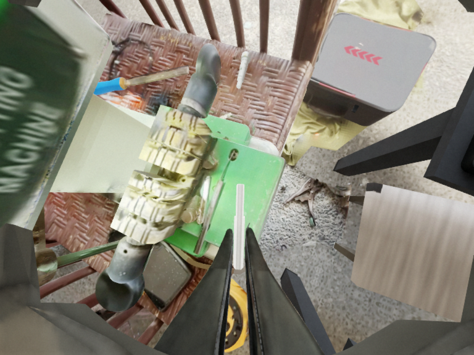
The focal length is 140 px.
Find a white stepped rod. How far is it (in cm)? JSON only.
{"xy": [237, 218], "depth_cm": 10.1}
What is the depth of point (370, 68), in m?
0.45
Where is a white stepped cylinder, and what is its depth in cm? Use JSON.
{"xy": [244, 60], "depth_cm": 24.0}
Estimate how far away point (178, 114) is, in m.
0.10
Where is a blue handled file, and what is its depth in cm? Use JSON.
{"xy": [102, 85], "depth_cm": 28.6}
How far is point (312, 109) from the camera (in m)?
0.57
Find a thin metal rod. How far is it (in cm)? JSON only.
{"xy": [215, 203], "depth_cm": 14.1}
